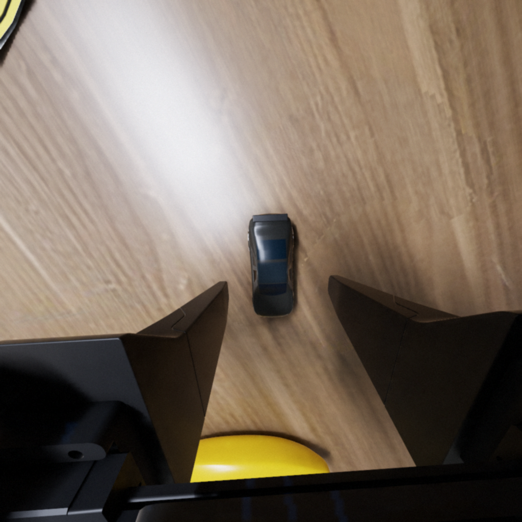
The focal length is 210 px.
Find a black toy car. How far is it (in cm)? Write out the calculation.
Pixel: (273, 284)
Edges: (270, 213), (271, 317)
Span in the image = √((271 − 270)² + (317 − 213)²) = 104 px
Real span ≈ 7.1 cm
Depth = focal length × real span / span in the image = 210 × 7.1 / 104 = 14.3 cm
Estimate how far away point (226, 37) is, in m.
0.115
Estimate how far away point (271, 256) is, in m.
0.125
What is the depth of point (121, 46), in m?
0.116
